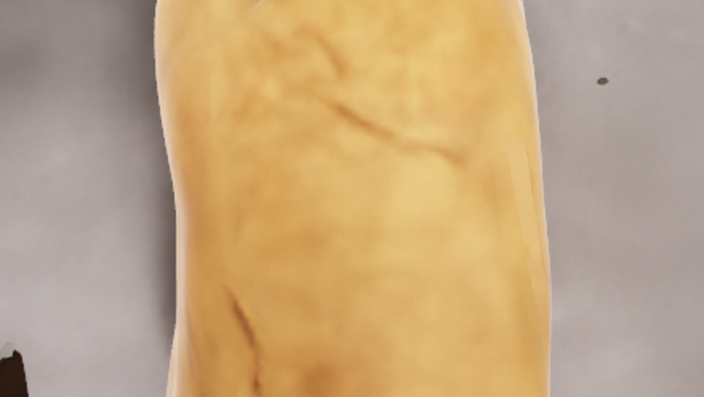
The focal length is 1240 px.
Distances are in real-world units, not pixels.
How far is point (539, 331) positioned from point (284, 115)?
0.038 metres

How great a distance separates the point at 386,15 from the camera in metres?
0.138

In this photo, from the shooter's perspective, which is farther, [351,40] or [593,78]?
[593,78]

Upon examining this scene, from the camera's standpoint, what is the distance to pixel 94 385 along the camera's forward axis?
0.188 m

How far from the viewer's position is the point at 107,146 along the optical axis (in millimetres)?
187

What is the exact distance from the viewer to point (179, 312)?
144 millimetres

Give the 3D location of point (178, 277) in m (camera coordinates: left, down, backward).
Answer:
(0.020, 0.009, -0.145)

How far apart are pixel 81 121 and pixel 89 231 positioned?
0.054ft

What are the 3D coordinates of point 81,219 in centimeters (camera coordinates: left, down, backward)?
(4.0, 0.3, -18.7)

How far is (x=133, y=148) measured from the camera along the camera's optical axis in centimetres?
18.7

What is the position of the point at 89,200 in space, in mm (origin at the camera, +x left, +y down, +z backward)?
(39, 0, -187)

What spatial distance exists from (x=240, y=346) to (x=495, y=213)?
0.031 m

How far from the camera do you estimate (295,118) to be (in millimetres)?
136

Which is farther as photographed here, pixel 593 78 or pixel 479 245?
pixel 593 78

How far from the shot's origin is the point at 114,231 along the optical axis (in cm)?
18.7

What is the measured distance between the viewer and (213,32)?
14.1cm

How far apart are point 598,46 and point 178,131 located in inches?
2.88

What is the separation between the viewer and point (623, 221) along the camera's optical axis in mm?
185

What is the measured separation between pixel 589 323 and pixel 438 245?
59mm

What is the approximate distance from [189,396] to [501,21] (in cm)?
5.6
